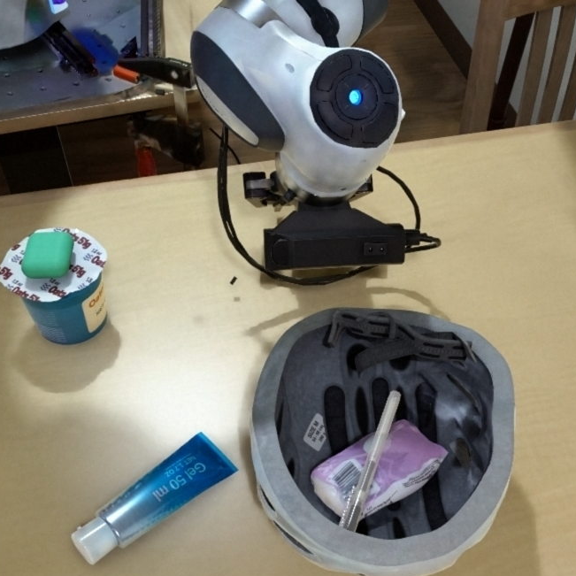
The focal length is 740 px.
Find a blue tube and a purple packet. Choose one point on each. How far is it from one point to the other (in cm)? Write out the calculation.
Blue tube: at (149, 496), depth ≈ 63.9 cm
Purple packet: at (414, 465), depth ≈ 63.1 cm
Difference across the image ≈ 22.9 cm
Depth difference = 63.9 − 63.1 = 0.8 cm
Distance = √(difference across the image² + depth difference²) = √(22.9² + 0.8²) = 22.9 cm
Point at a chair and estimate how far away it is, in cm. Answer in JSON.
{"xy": [472, 108], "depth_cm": 119.0}
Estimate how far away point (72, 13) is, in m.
1.028
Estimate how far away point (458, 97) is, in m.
2.383
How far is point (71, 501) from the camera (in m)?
0.657
